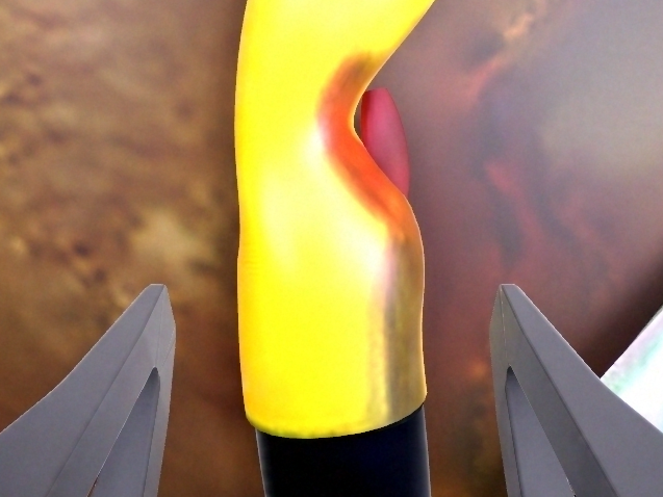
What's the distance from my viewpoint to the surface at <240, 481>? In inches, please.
The depth is 8.9 in.

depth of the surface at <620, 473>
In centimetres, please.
Estimated at 8.9 cm.

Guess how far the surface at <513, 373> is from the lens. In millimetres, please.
I'd estimate 131 mm.

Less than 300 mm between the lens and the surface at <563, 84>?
yes

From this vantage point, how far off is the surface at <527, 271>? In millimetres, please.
It's about 214 mm away.

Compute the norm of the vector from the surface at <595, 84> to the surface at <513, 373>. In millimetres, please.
Close to 107 mm.

